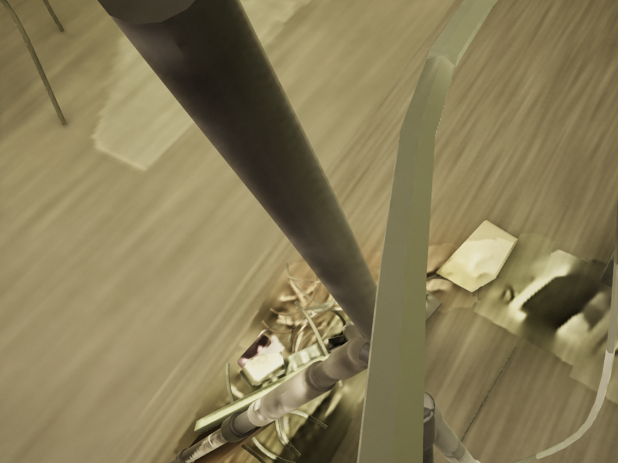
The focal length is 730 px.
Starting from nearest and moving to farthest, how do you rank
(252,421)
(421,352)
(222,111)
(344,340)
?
(421,352), (222,111), (252,421), (344,340)

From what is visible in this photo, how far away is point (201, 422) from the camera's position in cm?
139.0

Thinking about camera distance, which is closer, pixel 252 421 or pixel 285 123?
pixel 285 123

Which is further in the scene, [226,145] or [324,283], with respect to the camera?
[324,283]

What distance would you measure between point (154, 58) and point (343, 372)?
1.652ft

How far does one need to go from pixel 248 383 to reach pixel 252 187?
132.6 cm

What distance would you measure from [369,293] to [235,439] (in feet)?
2.002

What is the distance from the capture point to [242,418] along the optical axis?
84.2cm

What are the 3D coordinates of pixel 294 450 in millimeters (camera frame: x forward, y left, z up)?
(1395, 27, -419)

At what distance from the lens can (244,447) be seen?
1.400 metres

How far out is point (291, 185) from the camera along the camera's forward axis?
0.188 m

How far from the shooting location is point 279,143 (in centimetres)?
16.8

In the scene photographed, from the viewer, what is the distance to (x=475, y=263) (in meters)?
1.615

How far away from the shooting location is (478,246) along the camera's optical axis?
1641 millimetres

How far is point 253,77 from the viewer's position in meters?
0.142

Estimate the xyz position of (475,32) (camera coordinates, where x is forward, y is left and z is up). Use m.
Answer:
(0.094, -0.022, 0.026)

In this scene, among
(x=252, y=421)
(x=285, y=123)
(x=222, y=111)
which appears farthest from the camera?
(x=252, y=421)

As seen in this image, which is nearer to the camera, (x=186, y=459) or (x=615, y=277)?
(x=615, y=277)

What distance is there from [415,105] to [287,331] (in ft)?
4.904

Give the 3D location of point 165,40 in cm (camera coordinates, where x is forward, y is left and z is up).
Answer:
(12.0, 2.4, 3.2)

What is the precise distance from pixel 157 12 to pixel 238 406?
1.350m

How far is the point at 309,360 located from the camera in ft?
4.905

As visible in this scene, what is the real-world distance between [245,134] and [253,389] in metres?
1.351
